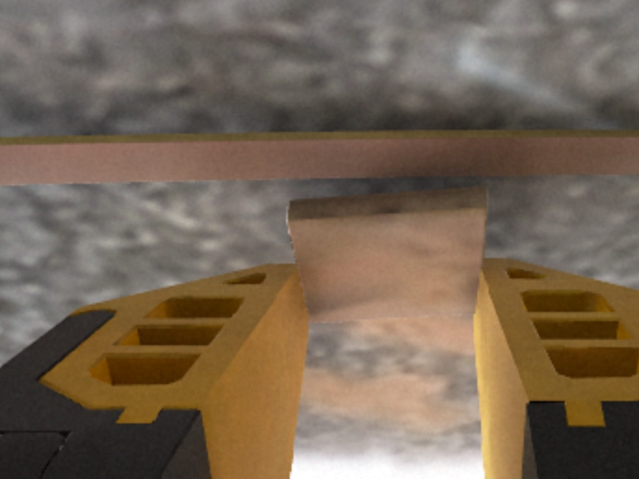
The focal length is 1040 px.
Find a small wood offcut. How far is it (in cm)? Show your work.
Location: (361, 279)
Edge pixels: (295, 263), (484, 249)
Size in the image = sqrt((484 - 295)**2 + (263 - 249)**2) = 190 px
Real size ~ 2.8 cm
Depth = focal length * real size / size in the image = 1040 * 2.8 / 190 = 15.3 cm
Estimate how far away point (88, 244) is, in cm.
16.5
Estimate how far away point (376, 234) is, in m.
0.148
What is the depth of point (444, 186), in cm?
15.6
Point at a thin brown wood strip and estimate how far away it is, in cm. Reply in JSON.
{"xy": [112, 155], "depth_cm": 13.8}
